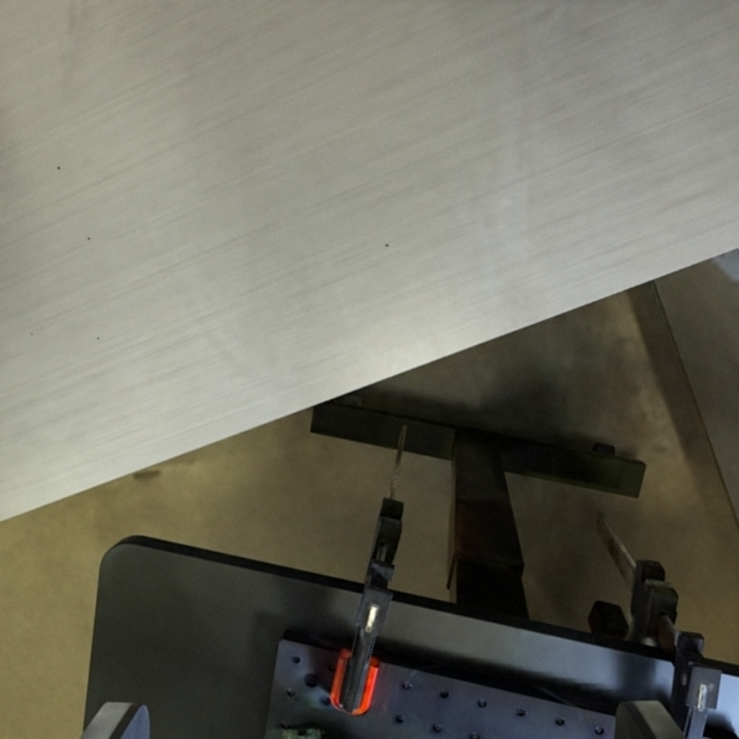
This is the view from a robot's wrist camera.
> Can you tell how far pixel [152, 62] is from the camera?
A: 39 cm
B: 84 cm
A
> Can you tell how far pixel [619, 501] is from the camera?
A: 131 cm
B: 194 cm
A
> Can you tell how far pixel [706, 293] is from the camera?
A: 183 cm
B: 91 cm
B
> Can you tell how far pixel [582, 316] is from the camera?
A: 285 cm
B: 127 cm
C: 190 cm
B
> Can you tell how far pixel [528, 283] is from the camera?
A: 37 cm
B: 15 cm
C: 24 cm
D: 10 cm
A
